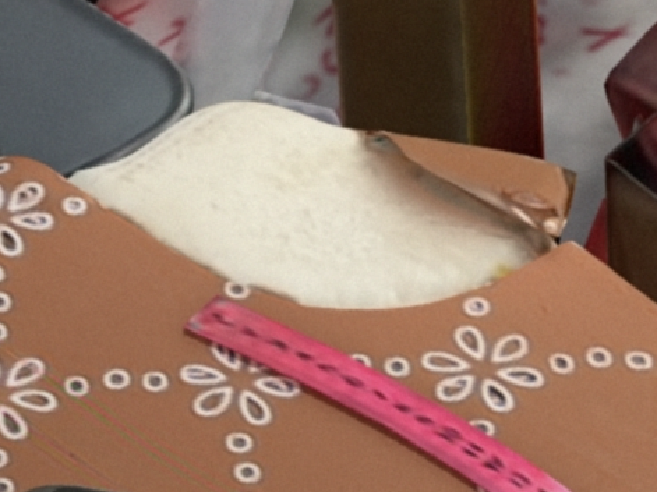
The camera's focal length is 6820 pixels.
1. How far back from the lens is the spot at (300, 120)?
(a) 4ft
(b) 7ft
b
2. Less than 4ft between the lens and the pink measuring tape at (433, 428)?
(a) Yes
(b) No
b
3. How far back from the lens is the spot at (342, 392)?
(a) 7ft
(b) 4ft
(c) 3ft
a
